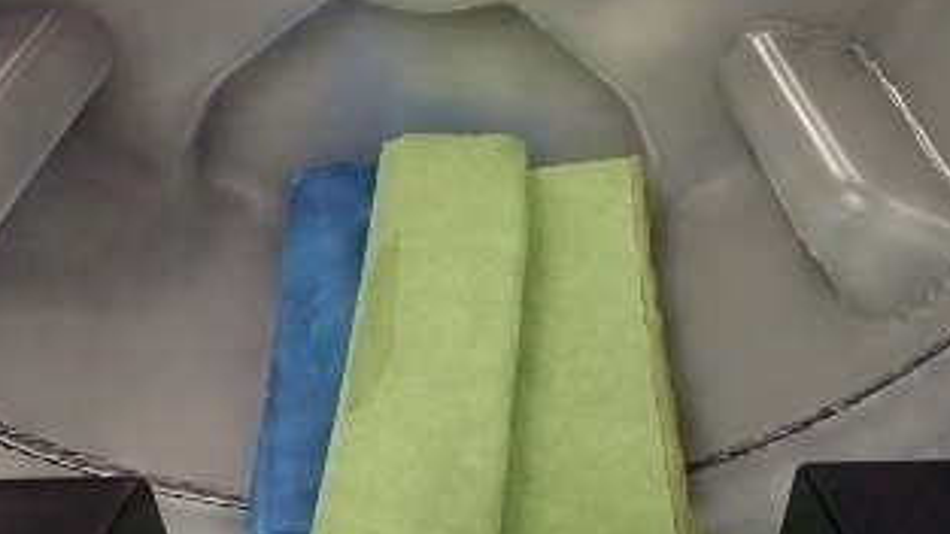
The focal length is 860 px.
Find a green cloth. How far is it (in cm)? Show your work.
Location: (471, 441)
Opposite edges: (349, 357), (670, 390)
Apparent span = sqrt((670 - 349)**2 + (390 - 357)**2) = 323 px
True span ~ 6.3 cm
Distance = focal length * true span / apparent span = 860 * 6.3 / 323 = 16.8 cm
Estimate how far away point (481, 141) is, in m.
0.20
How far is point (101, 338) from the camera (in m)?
0.18
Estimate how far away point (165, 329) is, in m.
0.19
